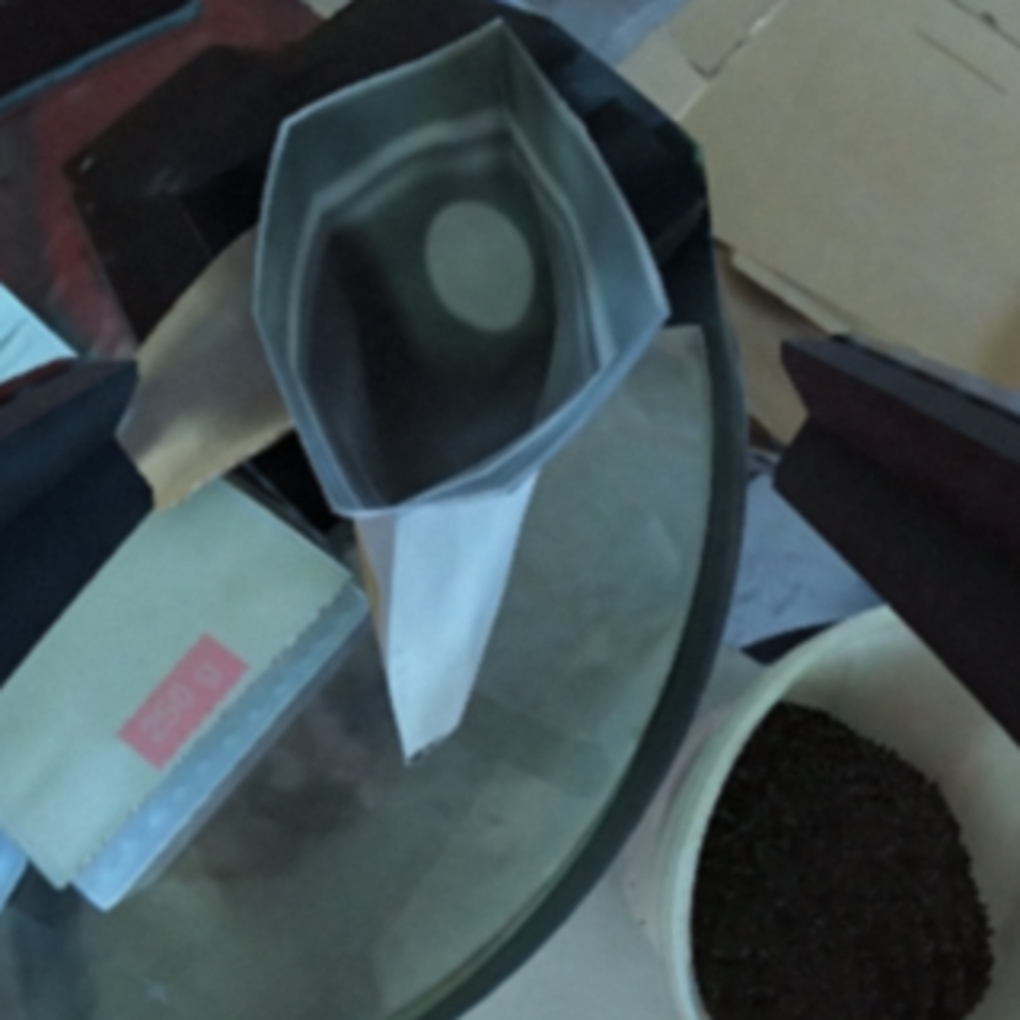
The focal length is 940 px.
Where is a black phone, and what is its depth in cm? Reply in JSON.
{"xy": [52, 23], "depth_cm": 39.6}
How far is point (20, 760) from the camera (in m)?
0.253
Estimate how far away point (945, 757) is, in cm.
50.2
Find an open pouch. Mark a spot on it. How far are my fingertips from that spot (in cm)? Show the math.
Where the fingertips would meet: at (460, 398), depth ≈ 13.0 cm
Open pouch: at (422, 409), depth ≈ 21.9 cm
Ahead = object depth − fingertip depth = 21.9 − 13.0 = 8.9 cm
Right of the fingertips ≈ -1.1 cm
Down from the fingertips ≈ -0.7 cm
Distance = √(ahead² + right² + down²) = √(8.9² + (-1.1)² + (-0.7)²) = 9.0 cm
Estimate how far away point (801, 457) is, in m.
0.114
